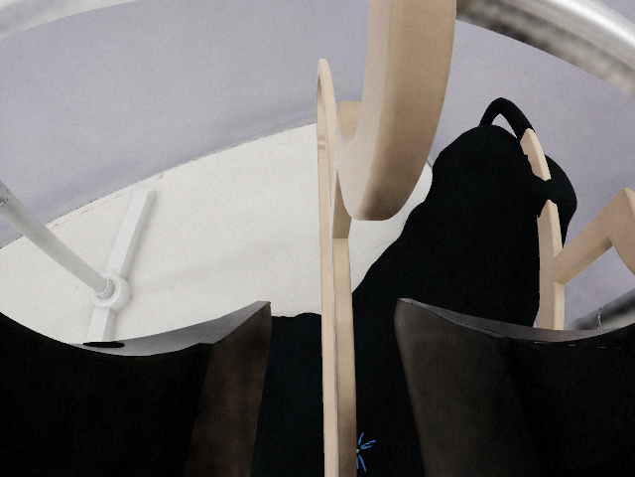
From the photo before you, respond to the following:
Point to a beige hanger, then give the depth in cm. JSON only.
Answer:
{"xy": [411, 46], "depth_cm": 2.7}

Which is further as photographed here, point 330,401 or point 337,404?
point 330,401

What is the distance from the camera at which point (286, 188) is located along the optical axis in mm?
515

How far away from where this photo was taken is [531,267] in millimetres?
151

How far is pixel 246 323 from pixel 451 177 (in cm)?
25.2

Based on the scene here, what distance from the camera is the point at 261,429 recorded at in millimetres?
307

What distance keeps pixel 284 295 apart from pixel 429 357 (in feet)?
1.216

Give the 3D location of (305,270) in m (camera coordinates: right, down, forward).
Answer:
(-0.017, 0.045, 0.451)

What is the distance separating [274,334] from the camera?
37.8 centimetres

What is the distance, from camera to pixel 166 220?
483 millimetres

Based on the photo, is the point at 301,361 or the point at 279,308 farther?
the point at 279,308

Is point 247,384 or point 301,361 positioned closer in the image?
point 247,384

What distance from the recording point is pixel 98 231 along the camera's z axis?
470 mm

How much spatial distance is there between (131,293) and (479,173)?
466mm

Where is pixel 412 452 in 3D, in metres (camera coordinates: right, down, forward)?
(0.064, 0.144, 0.181)

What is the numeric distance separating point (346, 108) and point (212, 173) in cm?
48.8

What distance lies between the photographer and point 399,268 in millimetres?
315

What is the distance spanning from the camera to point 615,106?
0.738 feet
